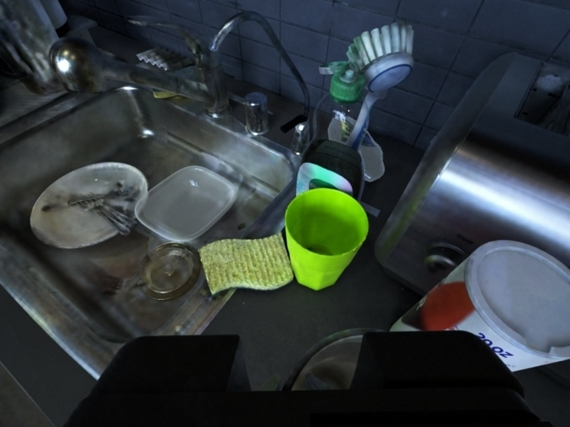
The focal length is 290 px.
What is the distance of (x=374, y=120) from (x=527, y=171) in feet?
1.15

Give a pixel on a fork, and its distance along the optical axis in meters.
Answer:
[107,218], 0.541 meters

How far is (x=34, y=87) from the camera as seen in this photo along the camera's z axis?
593 millimetres

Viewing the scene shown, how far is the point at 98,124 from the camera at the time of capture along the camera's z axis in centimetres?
64.1

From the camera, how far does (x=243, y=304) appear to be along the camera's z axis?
358mm

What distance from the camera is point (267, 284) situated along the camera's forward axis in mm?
355

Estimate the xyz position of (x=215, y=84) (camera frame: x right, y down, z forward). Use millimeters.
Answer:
(-127, -236, 525)

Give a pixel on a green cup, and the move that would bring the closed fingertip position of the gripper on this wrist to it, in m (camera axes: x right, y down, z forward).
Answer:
(317, 222), offset (0.037, -0.074, 0.218)

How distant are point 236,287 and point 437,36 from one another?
43.6 centimetres

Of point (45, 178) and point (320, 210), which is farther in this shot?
point (45, 178)

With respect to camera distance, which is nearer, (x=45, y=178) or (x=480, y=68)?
(x=480, y=68)

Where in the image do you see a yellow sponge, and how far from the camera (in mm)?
[255,258], 374 mm

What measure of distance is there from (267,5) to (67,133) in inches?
18.60

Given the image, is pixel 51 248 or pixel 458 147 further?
pixel 51 248

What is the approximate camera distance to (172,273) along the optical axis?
531 mm

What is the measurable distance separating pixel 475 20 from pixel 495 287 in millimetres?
359

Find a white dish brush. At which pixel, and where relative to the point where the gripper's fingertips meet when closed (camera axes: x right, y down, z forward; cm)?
(387, 56), offset (8.8, -22.5, 11.4)

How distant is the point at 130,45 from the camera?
0.76m

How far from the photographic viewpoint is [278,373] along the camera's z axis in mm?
314

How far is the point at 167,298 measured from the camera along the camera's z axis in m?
0.49

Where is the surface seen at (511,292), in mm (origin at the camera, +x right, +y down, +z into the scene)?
(147, 52, 187)
